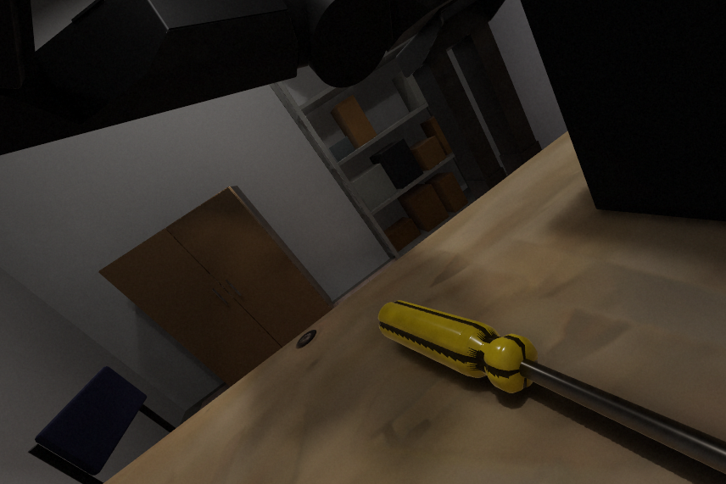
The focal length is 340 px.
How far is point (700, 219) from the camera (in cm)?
10.7
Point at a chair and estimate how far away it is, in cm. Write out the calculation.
Pixel: (81, 428)
Edge pixels: (65, 473), (143, 393)
Apparent span = sqrt((143 - 65)^2 + (473 - 393)^2) = 112 px
Actual span: about 36.7 cm
Distance from the camera = focal length * actual span / apparent span = 340 * 36.7 / 112 = 111.4 cm
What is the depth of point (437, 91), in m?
0.597
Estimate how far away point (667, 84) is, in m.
0.089
